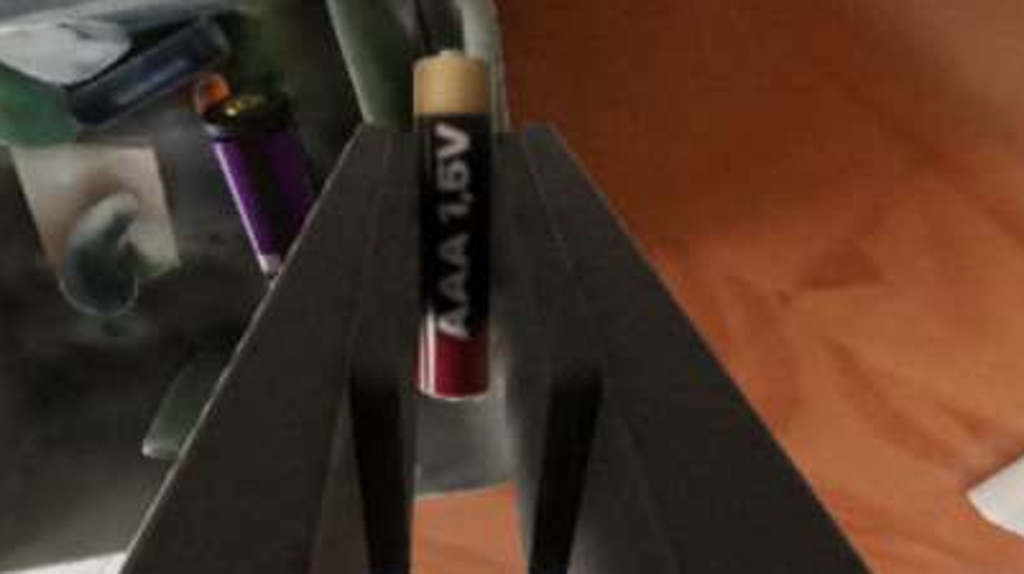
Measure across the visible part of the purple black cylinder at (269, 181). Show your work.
Physical span ~ 2.1 cm
Endpoints: (232, 197), (308, 166)
Span in the image = sqrt((308 - 232)**2 + (197 - 166)**2) = 82 px
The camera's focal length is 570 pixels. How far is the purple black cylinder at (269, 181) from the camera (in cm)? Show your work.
Distance = focal length * physical span / span in the image = 570 * 2.1 / 82 = 14.6 cm
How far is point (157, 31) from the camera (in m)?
0.15
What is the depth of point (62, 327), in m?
0.19
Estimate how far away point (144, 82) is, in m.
0.14
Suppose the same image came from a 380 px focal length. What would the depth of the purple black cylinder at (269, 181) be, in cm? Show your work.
Distance = focal length * physical span / span in the image = 380 * 2.1 / 82 = 9.7 cm
